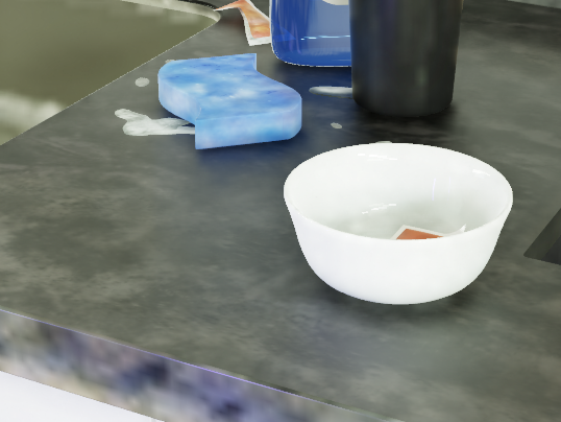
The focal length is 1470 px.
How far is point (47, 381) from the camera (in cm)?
75.9
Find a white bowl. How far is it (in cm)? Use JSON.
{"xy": [333, 193], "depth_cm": 81.1}
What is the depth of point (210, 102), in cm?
95.6
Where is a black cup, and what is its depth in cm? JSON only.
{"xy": [399, 32], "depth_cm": 95.9}
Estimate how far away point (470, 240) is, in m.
0.73
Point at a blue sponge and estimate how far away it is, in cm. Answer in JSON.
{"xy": [223, 113], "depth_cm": 94.0}
